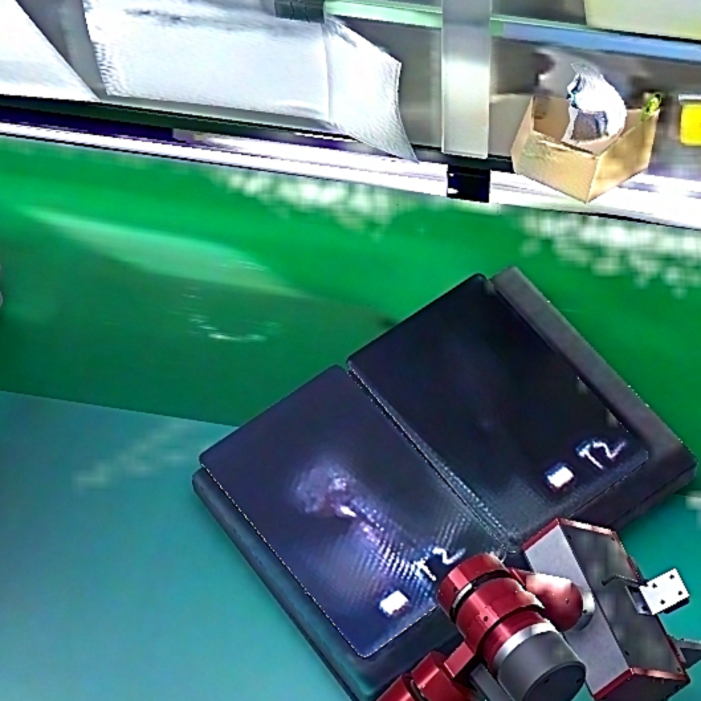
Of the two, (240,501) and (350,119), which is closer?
(240,501)

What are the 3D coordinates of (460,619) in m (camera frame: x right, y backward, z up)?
(0.082, -1.518, -0.200)

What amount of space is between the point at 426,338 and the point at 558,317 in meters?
0.13

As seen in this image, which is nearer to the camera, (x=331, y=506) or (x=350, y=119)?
(x=331, y=506)

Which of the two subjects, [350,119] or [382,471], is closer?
[382,471]

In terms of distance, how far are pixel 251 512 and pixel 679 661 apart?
1.394ft

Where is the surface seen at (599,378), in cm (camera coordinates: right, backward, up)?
(23.5, -192.7, -2.6)

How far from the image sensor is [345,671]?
1.79 m

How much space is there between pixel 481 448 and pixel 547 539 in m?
0.23

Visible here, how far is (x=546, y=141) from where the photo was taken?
75.50 inches

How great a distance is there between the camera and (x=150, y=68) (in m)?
2.00

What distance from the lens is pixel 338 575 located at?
182.6 centimetres

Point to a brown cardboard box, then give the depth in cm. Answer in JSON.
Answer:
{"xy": [546, 129], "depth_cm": 198.1}

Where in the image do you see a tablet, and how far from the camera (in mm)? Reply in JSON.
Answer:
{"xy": [504, 451], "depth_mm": 1883}

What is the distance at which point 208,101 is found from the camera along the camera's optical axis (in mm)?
2025

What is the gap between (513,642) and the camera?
1.48 m

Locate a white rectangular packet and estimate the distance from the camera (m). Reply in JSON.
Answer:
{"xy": [346, 72], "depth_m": 1.950}

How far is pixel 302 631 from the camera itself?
1850 millimetres

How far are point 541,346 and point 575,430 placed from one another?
0.09 metres

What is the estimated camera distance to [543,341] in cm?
194.0
